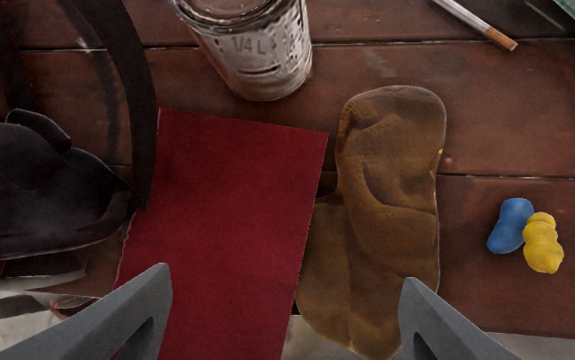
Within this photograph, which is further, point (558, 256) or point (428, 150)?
point (428, 150)

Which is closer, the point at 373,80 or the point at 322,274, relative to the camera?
the point at 322,274

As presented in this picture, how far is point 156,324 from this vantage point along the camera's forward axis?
10.1cm

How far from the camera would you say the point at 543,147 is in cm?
27.1

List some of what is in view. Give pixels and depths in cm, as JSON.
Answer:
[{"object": "blue yellow lumps", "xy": [518, 215], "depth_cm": 24.4}, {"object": "cigarette", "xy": [495, 33], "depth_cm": 28.4}, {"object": "small paint can", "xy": [260, 71], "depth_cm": 25.4}]

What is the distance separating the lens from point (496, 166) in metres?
0.273

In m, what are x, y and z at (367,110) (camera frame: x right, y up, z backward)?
(0.057, 0.049, -0.260)

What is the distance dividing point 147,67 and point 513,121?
26.5cm

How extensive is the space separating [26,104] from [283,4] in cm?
26.1

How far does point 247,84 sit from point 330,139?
0.078 m

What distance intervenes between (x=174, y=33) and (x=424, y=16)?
0.216 m

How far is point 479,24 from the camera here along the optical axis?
28.7cm

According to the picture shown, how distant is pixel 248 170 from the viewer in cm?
27.8

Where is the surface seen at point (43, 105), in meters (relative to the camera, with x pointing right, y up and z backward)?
(-0.224, 0.068, -0.338)

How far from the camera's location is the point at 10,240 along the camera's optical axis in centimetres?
19.1

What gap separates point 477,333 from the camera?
2.98 inches

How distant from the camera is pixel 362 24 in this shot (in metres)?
0.309

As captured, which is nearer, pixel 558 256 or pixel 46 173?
pixel 558 256
